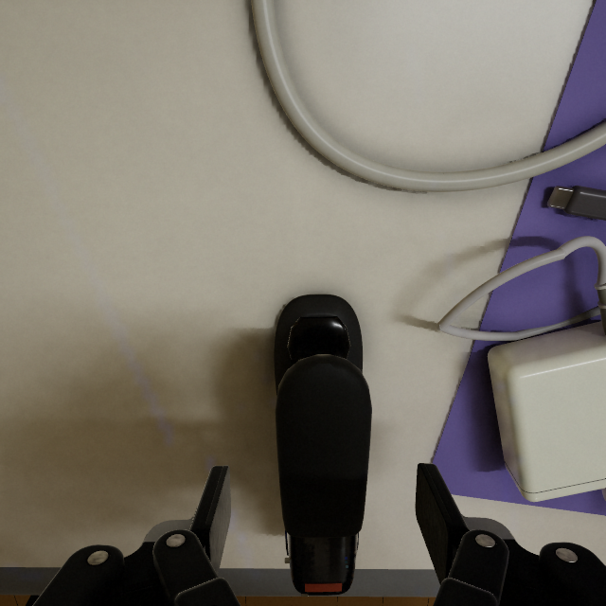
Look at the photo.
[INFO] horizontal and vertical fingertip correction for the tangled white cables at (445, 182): 4 centimeters to the right, then 11 centimeters up
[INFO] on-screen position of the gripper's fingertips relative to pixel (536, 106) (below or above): below
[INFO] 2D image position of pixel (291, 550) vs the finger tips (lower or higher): lower
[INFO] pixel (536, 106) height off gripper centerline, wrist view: 14 centimeters up
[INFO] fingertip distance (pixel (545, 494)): 10 centimeters
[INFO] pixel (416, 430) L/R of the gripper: right
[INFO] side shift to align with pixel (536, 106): 8 centimeters to the right
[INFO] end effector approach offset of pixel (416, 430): 5 centimeters
